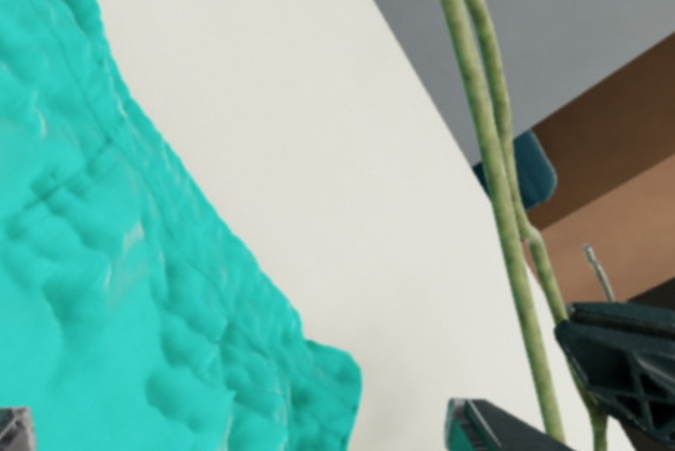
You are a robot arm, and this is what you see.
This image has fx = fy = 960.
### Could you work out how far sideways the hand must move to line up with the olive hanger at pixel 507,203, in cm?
Right 5.3 cm.

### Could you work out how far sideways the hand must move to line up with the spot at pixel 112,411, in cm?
Left 4.3 cm.

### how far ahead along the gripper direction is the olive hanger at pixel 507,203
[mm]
107 mm.

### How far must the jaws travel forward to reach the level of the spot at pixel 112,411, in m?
0.148 m.

